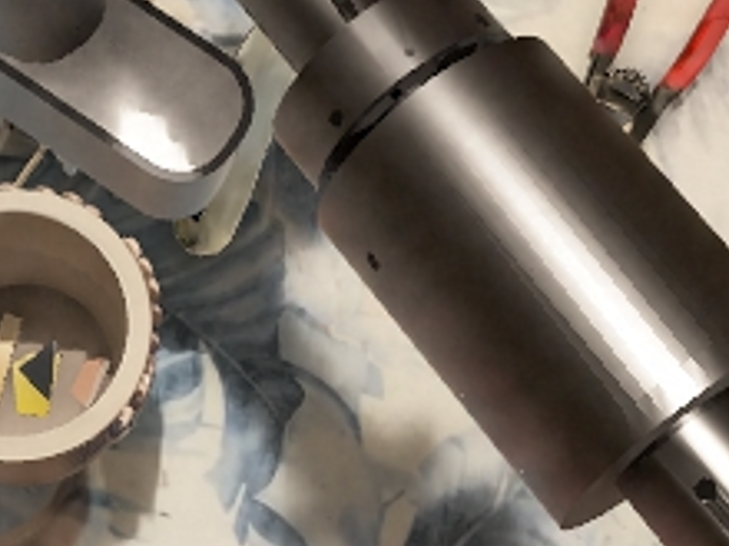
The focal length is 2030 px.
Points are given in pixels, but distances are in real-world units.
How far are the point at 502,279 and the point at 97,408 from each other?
25.8 centimetres

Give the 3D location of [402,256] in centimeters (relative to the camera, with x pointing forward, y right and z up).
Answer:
(47.0, 0.9, 0.4)

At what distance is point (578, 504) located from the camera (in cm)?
46.2

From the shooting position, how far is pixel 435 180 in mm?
464

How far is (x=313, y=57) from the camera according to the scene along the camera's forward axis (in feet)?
1.58

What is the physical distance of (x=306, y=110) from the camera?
486mm

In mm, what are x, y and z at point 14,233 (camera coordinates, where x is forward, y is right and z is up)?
(722, -125, 14)

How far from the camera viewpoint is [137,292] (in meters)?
0.69

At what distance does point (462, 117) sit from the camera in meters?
0.47

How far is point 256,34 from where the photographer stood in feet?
2.77

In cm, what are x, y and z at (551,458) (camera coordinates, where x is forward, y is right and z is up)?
(45.7, 4.1, -4.1)

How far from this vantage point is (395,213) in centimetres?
46.9

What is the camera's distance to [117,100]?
0.67 metres
